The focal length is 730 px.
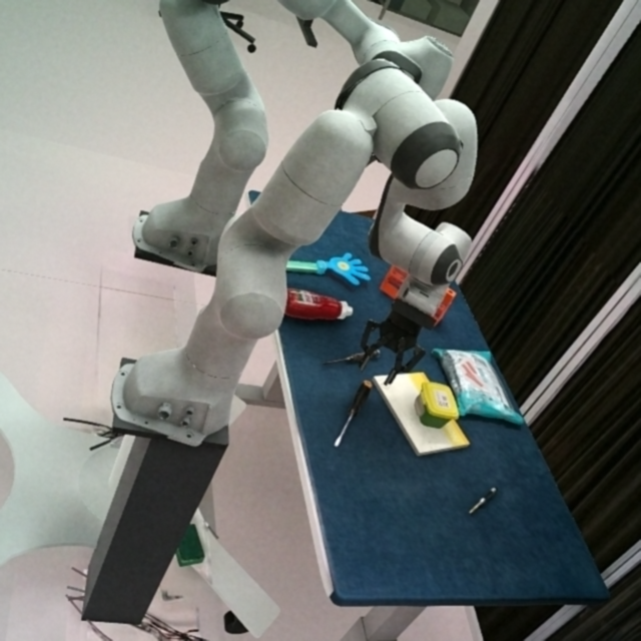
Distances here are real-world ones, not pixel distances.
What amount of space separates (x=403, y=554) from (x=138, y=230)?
92.3 centimetres

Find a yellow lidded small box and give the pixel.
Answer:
[435,404]

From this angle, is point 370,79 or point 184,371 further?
point 184,371

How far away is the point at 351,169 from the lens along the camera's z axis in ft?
3.298

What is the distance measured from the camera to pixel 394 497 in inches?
55.17

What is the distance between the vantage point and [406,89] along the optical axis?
1.016 metres

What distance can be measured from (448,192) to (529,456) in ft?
2.489

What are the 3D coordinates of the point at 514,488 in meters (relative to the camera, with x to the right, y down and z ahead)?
(0.414, 0.358, 1.553)

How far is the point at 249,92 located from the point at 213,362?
61.5cm

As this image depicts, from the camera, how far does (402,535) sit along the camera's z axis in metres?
1.340

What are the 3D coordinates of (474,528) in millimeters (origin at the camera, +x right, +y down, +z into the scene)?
(301, 406, 1423)

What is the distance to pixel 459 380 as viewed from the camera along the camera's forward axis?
1705 millimetres

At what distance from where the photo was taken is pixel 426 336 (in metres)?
1.844

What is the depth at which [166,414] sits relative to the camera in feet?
4.168

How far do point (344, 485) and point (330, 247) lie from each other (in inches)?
31.01

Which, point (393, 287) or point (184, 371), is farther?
point (393, 287)

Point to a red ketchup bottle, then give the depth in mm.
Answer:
(323, 309), 1692 mm

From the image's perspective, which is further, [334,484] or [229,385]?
[334,484]

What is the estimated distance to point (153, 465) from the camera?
1.359 metres
